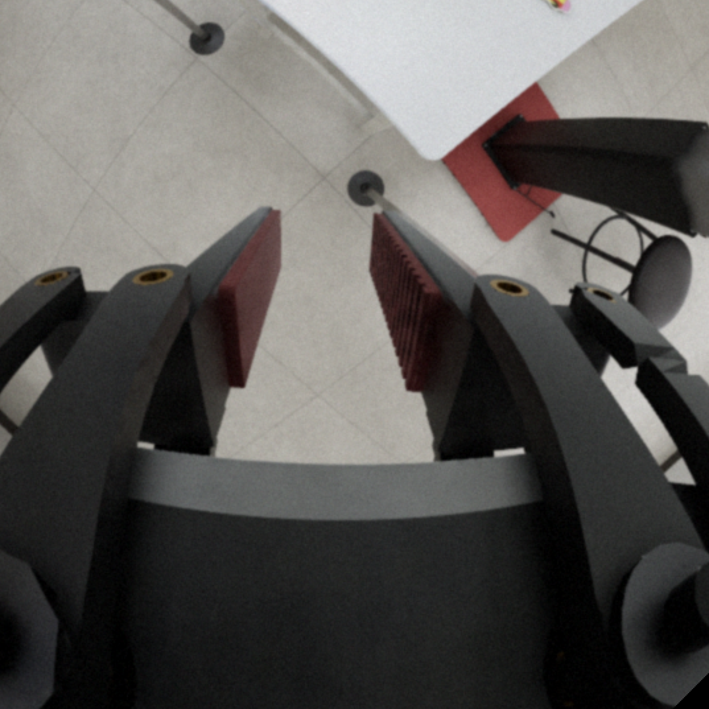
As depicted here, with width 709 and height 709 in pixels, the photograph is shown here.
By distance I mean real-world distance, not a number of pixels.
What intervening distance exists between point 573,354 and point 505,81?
1.608ft

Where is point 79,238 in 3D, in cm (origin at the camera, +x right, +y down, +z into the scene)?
(-104.7, -42.6, 105.5)

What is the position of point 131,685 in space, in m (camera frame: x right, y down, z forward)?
(-0.013, 0.022, 0.013)

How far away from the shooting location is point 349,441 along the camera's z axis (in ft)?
5.387

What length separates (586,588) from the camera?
0.015 m

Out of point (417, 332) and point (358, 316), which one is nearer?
point (417, 332)

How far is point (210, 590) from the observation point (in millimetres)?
17

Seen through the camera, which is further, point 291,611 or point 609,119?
point 609,119

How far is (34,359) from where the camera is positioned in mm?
1317

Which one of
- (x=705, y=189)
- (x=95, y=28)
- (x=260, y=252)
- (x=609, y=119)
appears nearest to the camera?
(x=260, y=252)

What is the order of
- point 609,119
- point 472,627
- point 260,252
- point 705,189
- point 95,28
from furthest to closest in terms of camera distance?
1. point 95,28
2. point 609,119
3. point 705,189
4. point 260,252
5. point 472,627

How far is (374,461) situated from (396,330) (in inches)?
68.02

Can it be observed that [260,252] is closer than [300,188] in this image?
Yes

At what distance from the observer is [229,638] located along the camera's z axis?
0.015 meters

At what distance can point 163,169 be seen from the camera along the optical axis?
0.977m

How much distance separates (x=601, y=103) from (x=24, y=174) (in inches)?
90.36

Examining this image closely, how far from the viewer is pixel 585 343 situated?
0.162ft

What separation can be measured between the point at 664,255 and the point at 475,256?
67.0 cm

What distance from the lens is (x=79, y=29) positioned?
2.064 feet

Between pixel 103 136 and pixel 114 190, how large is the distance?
0.209 metres

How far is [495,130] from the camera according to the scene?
0.959 meters

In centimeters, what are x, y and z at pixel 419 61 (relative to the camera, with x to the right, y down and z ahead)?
(8.8, -34.3, 32.8)

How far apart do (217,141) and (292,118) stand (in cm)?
25.5
